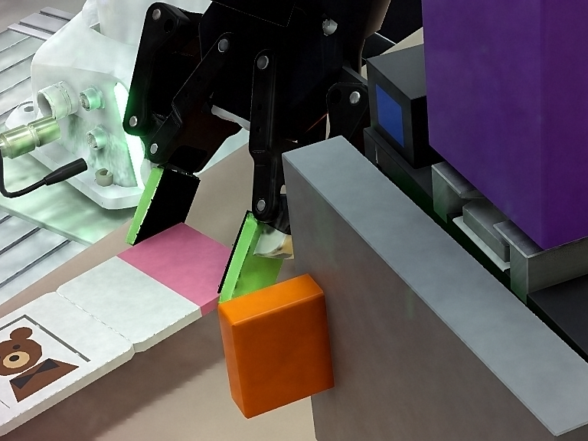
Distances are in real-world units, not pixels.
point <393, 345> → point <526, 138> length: 59 mm.
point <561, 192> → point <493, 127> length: 19 mm.
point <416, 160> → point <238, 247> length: 268 mm.
